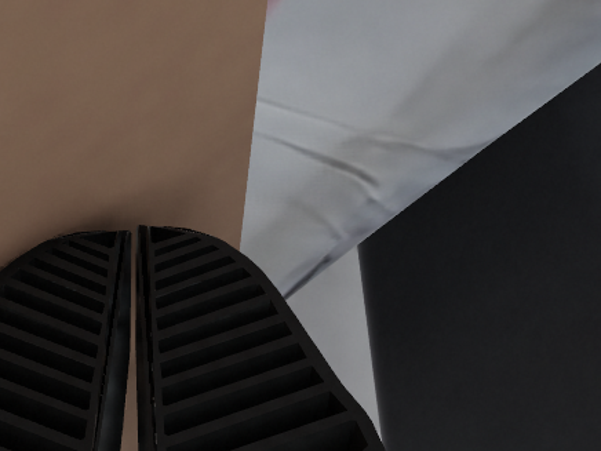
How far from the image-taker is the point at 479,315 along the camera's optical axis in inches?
17.81

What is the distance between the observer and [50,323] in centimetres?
11.6

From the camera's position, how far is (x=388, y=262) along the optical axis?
1.686 feet

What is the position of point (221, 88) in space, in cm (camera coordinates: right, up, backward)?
(-1.0, 1.7, -13.6)

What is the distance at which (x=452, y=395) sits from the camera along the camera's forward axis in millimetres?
454

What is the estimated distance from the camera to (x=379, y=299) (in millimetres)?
512

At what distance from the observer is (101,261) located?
0.124 m

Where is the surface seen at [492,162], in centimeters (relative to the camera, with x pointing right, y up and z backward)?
(8.1, 2.8, -46.9)

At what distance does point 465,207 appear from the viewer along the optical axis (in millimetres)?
477

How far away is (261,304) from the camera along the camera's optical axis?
0.121 meters

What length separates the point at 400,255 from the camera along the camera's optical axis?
50.7 cm

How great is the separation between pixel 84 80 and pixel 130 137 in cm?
1.6

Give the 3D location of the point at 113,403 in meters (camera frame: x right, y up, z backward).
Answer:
(-0.021, -0.020, -0.120)
